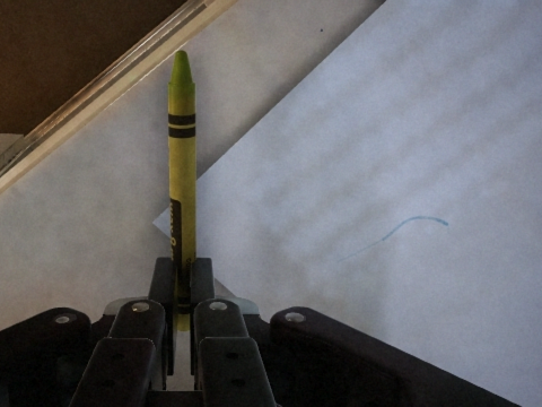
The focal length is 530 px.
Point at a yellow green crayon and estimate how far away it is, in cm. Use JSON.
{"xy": [185, 91], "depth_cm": 14.8}
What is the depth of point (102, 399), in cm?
9.0
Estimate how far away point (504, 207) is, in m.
0.197
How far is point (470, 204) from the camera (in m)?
0.196
